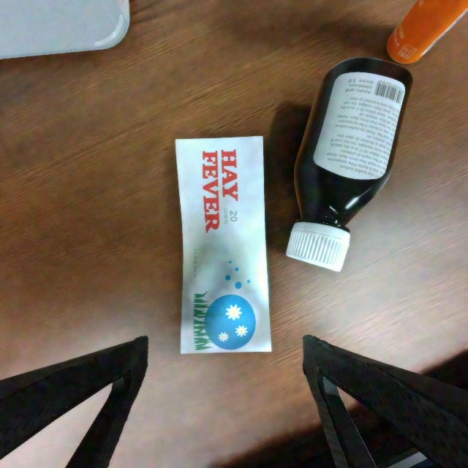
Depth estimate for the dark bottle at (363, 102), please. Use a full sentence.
The range from the camera to the dark bottle at (363, 102) is 7.2 centimetres.
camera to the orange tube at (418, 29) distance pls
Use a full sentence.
The orange tube at (418, 29) appears at a camera distance of 9.2 centimetres.
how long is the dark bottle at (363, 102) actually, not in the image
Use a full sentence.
The longest side of the dark bottle at (363, 102) is approximately 9.3 centimetres.
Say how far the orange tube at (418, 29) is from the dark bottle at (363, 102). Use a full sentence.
The Euclidean distance from the orange tube at (418, 29) to the dark bottle at (363, 102) measures 8.4 centimetres.
